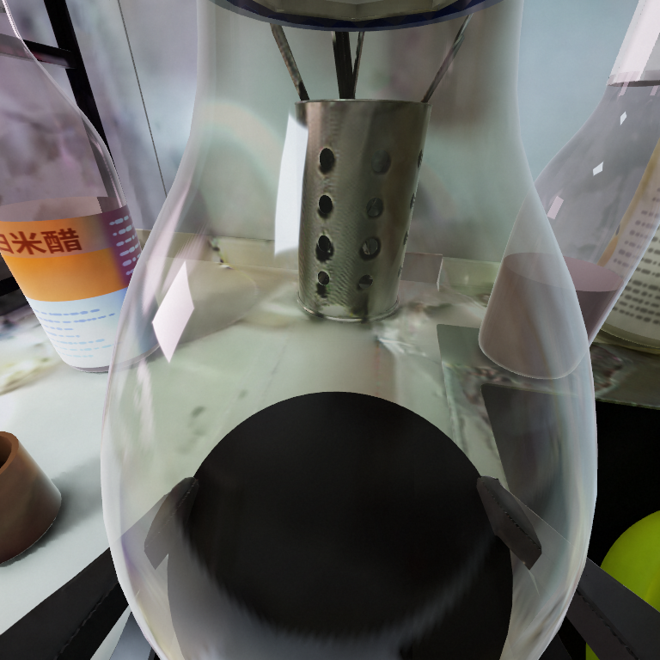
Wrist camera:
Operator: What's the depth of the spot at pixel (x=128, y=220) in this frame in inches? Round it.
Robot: It's about 8 inches away.
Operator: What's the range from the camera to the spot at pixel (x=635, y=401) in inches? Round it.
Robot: Estimated at 8 inches.
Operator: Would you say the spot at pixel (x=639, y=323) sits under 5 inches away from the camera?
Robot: No
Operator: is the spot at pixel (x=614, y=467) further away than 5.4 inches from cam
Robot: Yes
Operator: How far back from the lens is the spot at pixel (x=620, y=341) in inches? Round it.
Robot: About 10 inches.
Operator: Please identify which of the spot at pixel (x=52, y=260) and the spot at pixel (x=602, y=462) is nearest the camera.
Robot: The spot at pixel (x=52, y=260) sits closer.
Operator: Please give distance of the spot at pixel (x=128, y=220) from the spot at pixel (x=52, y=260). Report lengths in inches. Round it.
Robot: About 2 inches apart.
